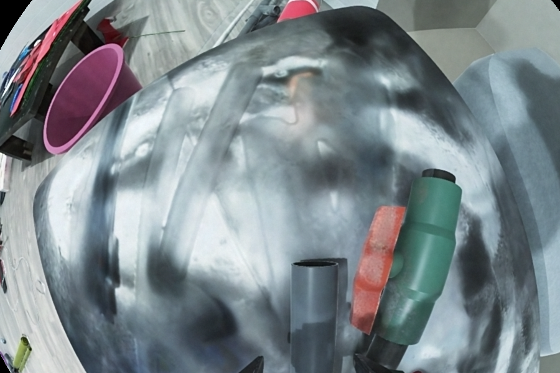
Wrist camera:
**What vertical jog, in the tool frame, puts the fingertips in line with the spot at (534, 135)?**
up by 17.1 cm

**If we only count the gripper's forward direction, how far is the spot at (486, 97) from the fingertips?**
5.4 cm

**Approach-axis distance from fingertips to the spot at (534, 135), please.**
2.7 cm

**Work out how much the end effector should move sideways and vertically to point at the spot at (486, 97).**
right by 23.2 cm, then up by 22.3 cm

